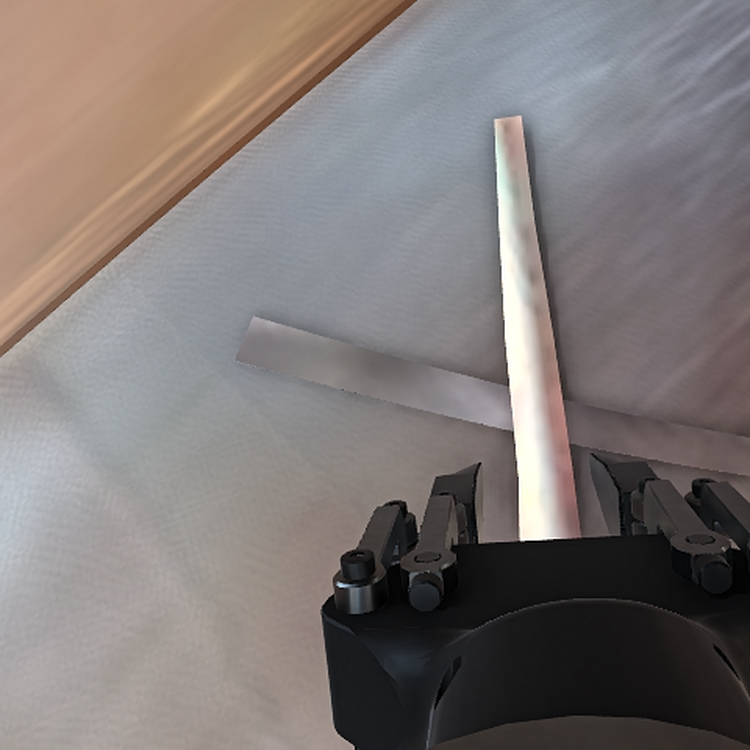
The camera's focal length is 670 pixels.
Query: How far away from the viewer does point (35, 149) sit? Write numbers in words.
Result: Three hundred twenty-five millimetres.
Query: Point (35, 149) sideways from the fingers: how far? Write numbers in words.
Result: Left: two hundred forty millimetres.
Query: Quick one: fingertip distance to point (183, 308)? Write numbers in words.
Result: One hundred sixty-four millimetres.
Query: how far left or right do the fingers have to go to be in line with point (617, 55)
Write numbers in words.
Result: Right: forty-two millimetres.
